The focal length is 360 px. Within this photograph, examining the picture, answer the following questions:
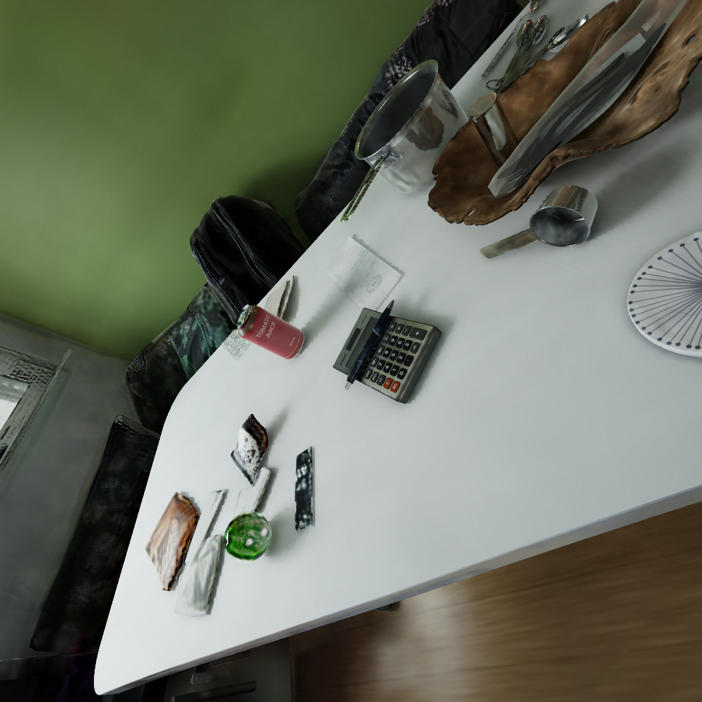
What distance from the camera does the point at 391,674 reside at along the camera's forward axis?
1044 millimetres

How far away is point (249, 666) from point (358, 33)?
2053mm

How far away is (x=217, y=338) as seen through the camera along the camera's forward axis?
1632mm

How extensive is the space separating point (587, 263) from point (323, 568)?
16.86 inches

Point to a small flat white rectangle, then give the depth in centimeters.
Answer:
(247, 501), 59.2 centimeters

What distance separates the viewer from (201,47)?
1.06 meters

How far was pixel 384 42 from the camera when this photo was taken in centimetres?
108.1

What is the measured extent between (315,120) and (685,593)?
5.096ft

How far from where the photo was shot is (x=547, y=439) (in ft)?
0.98

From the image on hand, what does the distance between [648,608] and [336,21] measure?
1633 millimetres

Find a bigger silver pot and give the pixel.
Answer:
[393,140]

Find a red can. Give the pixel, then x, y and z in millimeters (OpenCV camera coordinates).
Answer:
(288, 343), at (-117, -14, 678)

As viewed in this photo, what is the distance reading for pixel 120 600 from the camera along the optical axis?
2.760 ft

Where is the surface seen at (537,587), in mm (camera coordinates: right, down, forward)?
(452, 574, 876)

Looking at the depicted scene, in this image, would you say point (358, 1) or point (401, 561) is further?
point (358, 1)

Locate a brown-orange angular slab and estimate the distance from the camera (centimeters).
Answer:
[179,507], 76.9 centimeters

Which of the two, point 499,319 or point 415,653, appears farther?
point 415,653

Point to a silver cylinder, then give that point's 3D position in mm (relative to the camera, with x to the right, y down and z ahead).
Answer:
[504, 143], at (188, -254, 441)

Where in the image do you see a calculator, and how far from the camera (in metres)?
(395, 360), 0.456 metres

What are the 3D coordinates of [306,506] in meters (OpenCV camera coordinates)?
(-0.059, 0.209, 0.484)

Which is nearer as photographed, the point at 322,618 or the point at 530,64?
the point at 322,618

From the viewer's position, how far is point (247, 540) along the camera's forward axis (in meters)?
0.48

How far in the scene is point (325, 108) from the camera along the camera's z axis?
1193mm
